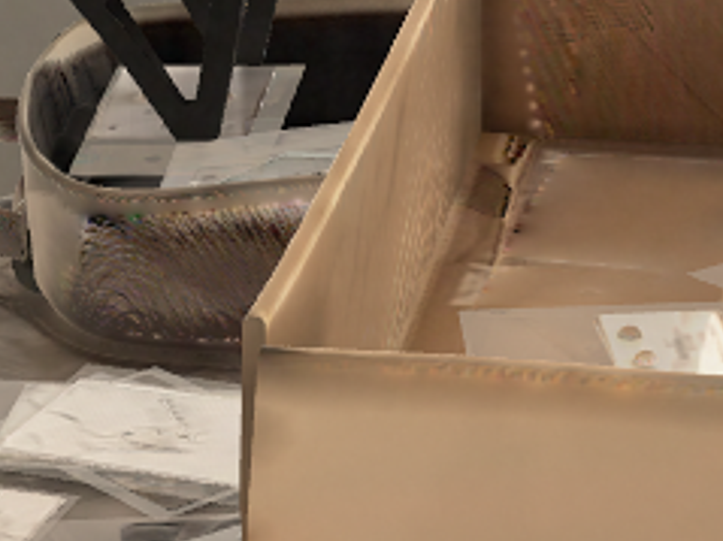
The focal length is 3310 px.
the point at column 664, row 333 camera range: 80 centimeters
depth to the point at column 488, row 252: 85 centimeters
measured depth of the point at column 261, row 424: 63 centimeters
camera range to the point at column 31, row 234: 111 centimeters
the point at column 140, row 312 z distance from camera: 107 centimeters
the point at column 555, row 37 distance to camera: 92 centimeters
